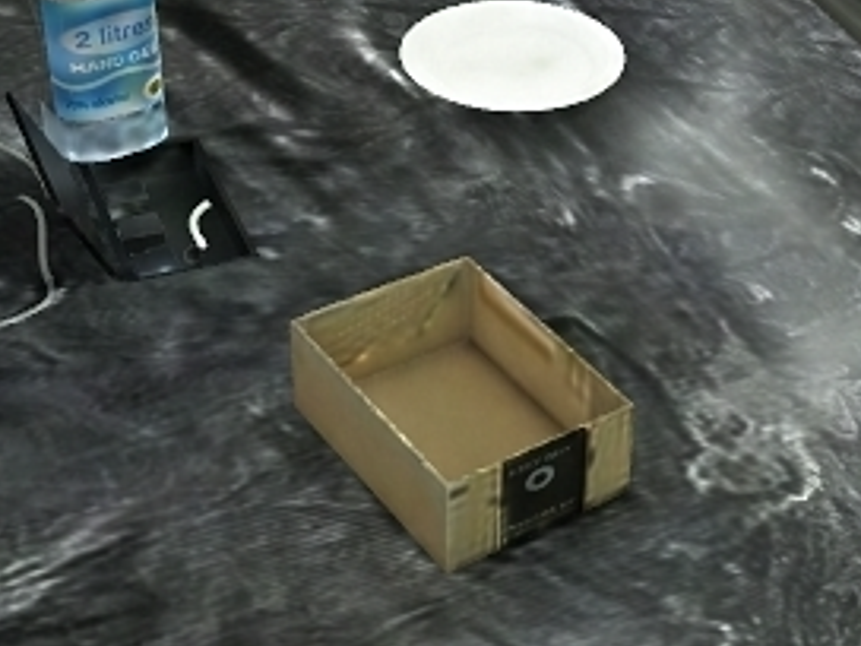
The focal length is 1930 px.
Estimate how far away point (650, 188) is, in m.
1.832
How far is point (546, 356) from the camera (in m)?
1.513
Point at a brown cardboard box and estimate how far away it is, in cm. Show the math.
Position in the image: (413, 419)
Endpoints: (369, 487), (547, 327)
Apparent size = sqrt((547 - 369)**2 + (487 - 327)**2) = 239 px
Physical size ~ 18.4 cm
Depth = focal length * physical size / apparent size = 1930 * 18.4 / 239 = 148.6 cm
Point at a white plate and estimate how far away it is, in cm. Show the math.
Position in the image: (511, 42)
Endpoints: (398, 55), (623, 55)
Apparent size = 623 - 398 = 225 px
Physical size ~ 23.0 cm
Depth = focal length * physical size / apparent size = 1930 * 23.0 / 225 = 197.3 cm
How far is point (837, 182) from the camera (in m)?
1.867
